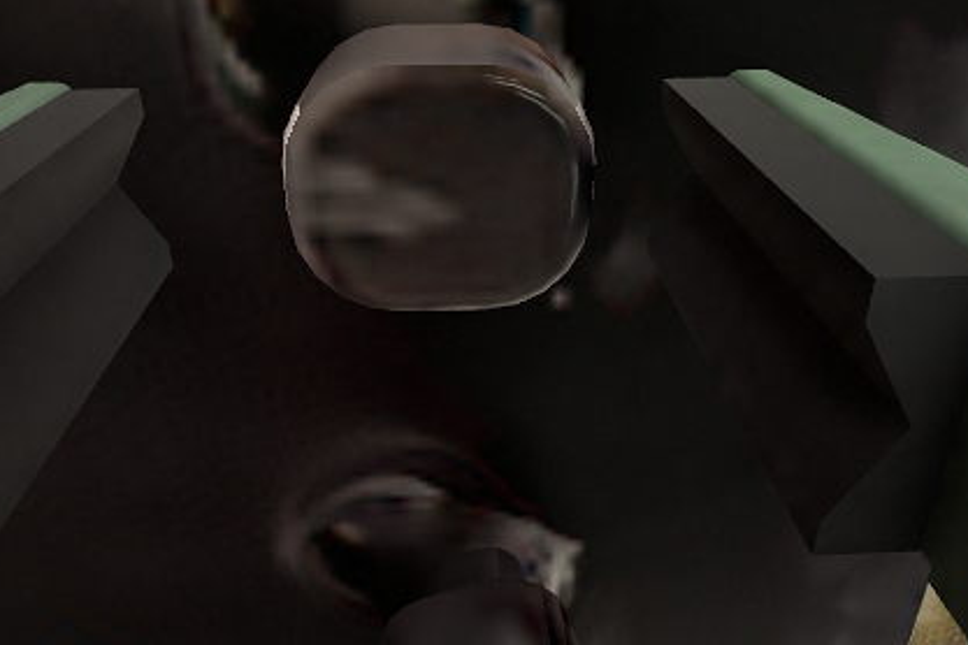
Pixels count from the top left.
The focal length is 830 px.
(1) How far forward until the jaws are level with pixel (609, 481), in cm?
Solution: approximately 2.2 cm
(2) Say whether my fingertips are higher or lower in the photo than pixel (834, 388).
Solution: higher
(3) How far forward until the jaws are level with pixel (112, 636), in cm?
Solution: approximately 2.2 cm
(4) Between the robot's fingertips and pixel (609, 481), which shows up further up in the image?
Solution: the robot's fingertips
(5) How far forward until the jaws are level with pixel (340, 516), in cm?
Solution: approximately 2.2 cm
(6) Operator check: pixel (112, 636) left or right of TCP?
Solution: left
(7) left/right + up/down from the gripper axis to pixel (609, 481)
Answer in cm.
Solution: right: 3.3 cm / down: 6.9 cm
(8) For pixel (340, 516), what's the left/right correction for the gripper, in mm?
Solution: left: 16 mm
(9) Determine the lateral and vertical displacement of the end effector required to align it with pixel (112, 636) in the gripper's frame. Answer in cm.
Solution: left: 6.3 cm / down: 10.4 cm
